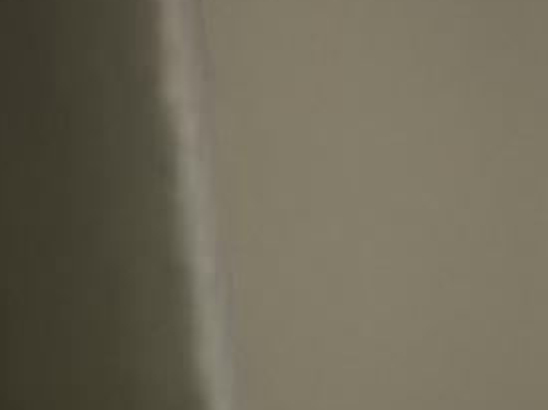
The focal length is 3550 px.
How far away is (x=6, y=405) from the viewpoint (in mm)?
951

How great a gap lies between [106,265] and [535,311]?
13.7cm

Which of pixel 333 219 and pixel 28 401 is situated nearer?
pixel 333 219

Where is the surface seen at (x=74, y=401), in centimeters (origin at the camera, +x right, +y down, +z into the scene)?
(-5.4, 5.3, 96.1)

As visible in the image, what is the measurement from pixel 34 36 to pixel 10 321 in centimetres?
8.7

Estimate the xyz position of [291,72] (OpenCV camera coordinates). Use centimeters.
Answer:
(0.4, -3.3, 87.4)

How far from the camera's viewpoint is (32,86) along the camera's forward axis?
898 millimetres

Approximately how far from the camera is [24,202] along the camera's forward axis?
0.917 meters

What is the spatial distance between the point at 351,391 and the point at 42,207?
3.69 inches

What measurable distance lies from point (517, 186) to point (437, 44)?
1.52 inches

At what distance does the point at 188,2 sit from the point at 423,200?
8.8 cm

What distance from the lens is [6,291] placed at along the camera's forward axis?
93.0 centimetres

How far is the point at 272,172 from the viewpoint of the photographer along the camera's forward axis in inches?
35.50

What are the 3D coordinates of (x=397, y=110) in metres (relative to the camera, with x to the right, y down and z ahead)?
(0.030, -0.023, 0.853)

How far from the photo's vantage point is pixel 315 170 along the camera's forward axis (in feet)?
2.914

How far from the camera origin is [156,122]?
92.2 cm

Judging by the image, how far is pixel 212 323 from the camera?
3.175ft

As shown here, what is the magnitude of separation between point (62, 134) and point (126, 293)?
2.30 inches

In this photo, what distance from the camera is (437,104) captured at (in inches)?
33.11
